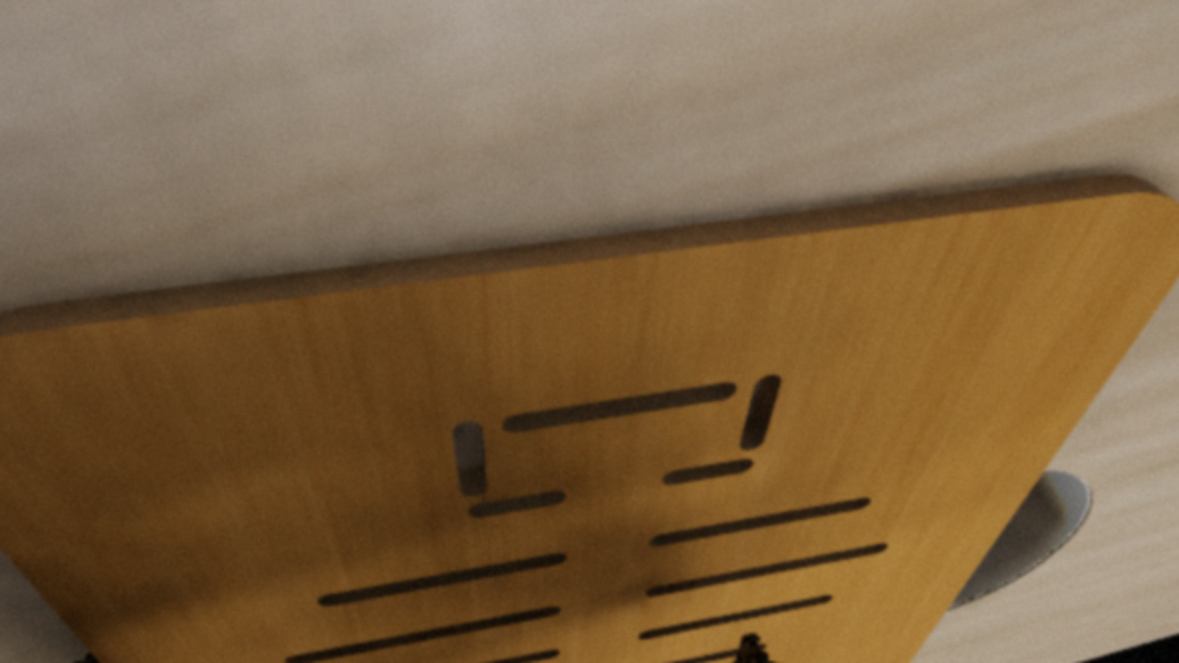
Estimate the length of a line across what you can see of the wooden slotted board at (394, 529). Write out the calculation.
Physical span ≈ 14.0 cm
Opposite edges: (24, 574), (1059, 449)
Span in the image = sqrt((1059 - 24)^2 + (574 - 449)^2) = 1043 px
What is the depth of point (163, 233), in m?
0.071
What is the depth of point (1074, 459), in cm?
13.4
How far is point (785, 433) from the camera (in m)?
0.104
